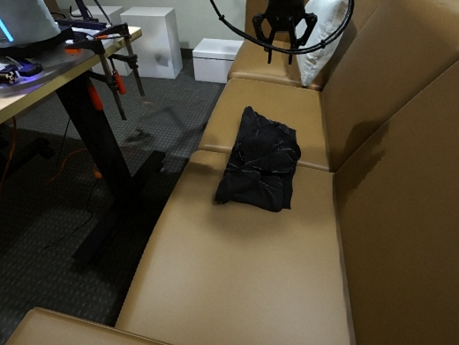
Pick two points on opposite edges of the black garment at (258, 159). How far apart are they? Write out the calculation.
True size ≈ 21.3 cm
Edge pixels: (230, 154), (296, 166)
Size in the image = √((296 − 230)² + (166 − 154)²) = 67 px
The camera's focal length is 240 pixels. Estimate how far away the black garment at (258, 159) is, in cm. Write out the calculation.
Distance = focal length × true size ÷ size in the image = 240 × 21.3 ÷ 67 = 76.3 cm
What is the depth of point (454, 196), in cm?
37.7
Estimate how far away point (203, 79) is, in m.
2.175
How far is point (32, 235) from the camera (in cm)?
112.1
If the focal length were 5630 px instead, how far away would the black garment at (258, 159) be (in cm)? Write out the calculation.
Distance = focal length × true size ÷ size in the image = 5630 × 21.3 ÷ 67 = 1789.8 cm
